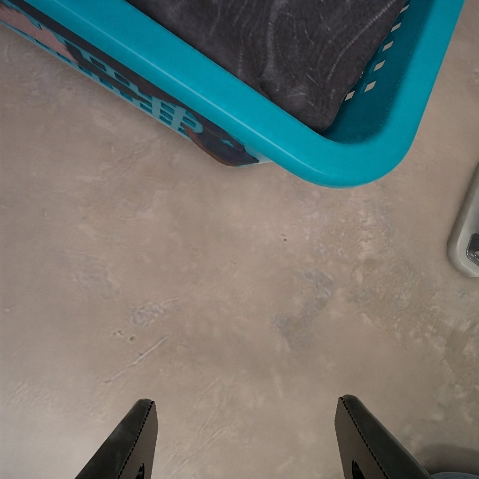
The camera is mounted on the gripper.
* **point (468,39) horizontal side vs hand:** right
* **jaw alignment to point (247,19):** right: 0.2 centimeters / up: 10.6 centimeters
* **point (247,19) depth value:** 12.1 centimeters
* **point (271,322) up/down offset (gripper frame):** down: 5.5 centimeters
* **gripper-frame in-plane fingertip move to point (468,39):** right: 22.0 centimeters / up: 12.3 centimeters
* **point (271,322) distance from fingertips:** 12.1 centimeters
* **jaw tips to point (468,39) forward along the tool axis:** 29.9 centimeters
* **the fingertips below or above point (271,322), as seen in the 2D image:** below
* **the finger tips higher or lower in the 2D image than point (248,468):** higher
